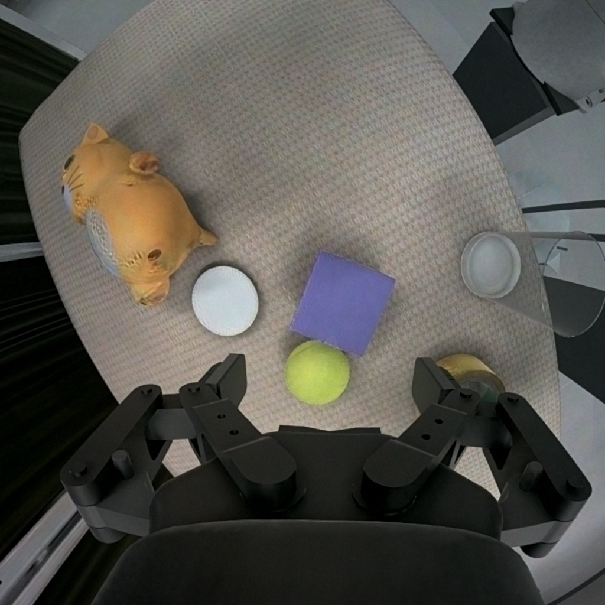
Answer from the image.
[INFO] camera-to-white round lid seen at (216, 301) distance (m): 0.319
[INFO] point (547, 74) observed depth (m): 0.207
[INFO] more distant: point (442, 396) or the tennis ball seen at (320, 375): tennis ball seen at (320, 375)
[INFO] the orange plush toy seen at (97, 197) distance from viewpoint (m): 0.228
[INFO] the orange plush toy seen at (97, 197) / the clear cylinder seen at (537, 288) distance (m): 0.367
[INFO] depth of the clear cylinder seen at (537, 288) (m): 0.157
